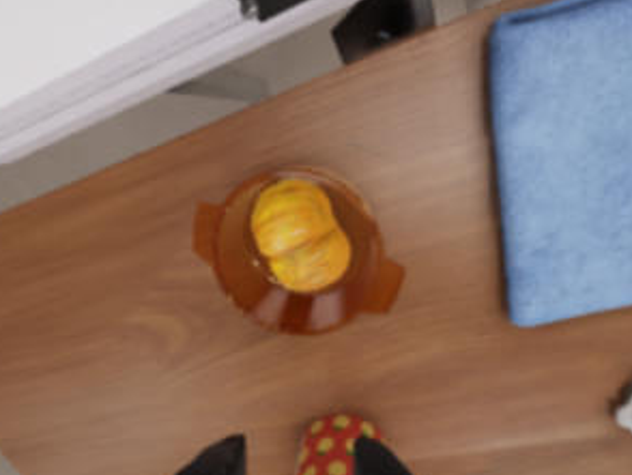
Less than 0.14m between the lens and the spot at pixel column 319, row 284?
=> no
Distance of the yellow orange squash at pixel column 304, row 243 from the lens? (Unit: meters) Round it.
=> around 0.19m
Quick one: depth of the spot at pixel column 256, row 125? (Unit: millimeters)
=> around 205mm
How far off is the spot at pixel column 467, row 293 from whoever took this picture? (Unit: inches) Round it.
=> around 9in
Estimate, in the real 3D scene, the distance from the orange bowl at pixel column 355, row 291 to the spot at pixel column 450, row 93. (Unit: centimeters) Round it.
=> around 11cm
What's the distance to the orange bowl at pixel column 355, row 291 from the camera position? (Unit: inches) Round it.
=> around 8in
